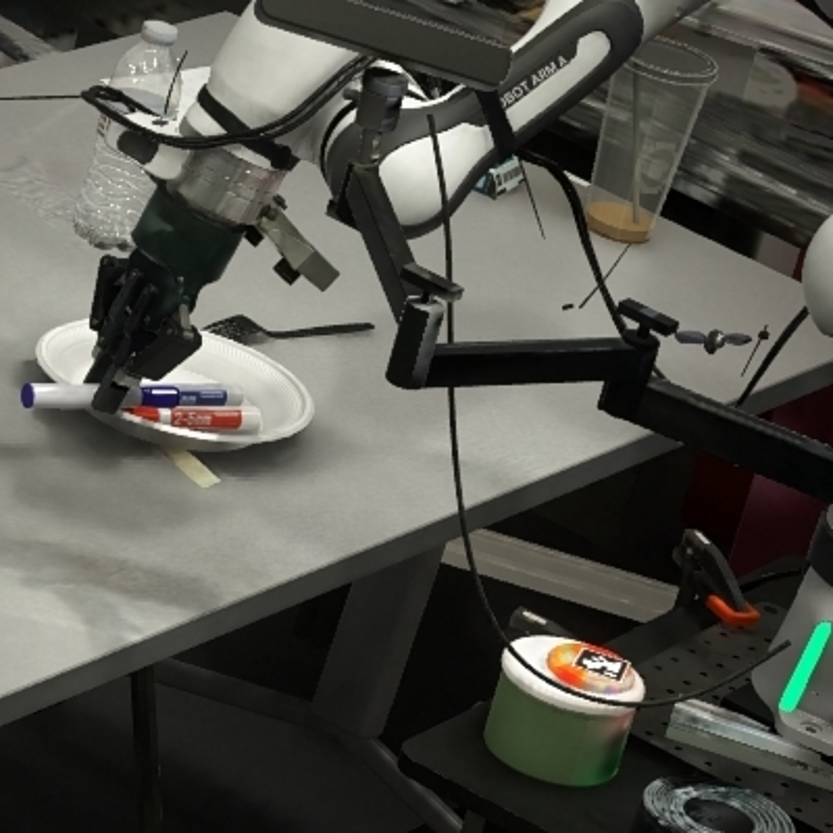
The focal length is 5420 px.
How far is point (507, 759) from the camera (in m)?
3.841
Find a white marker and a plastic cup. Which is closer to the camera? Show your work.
White marker: at (30, 400), depth ≈ 407.4 cm
Plastic cup: at (652, 136), depth ≈ 480.1 cm
Comparison: 407.4 < 480.1
Answer: white marker
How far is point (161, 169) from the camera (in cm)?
402.7
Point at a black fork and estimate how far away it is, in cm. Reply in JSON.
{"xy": [238, 321], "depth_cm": 443.8}
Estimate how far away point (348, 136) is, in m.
3.959
